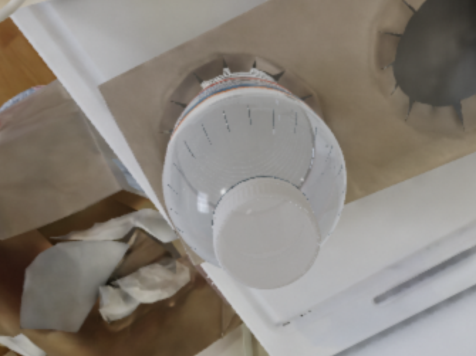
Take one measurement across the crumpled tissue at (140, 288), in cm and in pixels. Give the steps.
Actual size ~ 13.3 cm
Opposite edges: (99, 308), (187, 267)
Apparent size = sqrt((187 - 99)**2 + (308 - 267)**2) = 97 px
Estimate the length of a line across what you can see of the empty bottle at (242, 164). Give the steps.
Actual size ~ 5.8 cm
Opposite edges: (162, 181), (338, 144)
Apparent size = sqrt((338 - 162)**2 + (181 - 144)**2) = 180 px
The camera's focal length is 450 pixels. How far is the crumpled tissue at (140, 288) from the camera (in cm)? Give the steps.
Depth = focal length * actual size / apparent size = 450 * 13.3 / 97 = 61.7 cm
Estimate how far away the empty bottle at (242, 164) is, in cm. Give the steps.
Depth = focal length * actual size / apparent size = 450 * 5.8 / 180 = 14.5 cm
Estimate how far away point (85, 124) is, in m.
0.56
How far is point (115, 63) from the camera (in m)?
0.28
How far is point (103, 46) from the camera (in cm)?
28.0
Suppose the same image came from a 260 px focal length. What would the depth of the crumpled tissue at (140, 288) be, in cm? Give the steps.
Depth = focal length * actual size / apparent size = 260 * 13.3 / 97 = 35.6 cm
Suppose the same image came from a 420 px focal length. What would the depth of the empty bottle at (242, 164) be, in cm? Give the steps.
Depth = focal length * actual size / apparent size = 420 * 5.8 / 180 = 13.5 cm
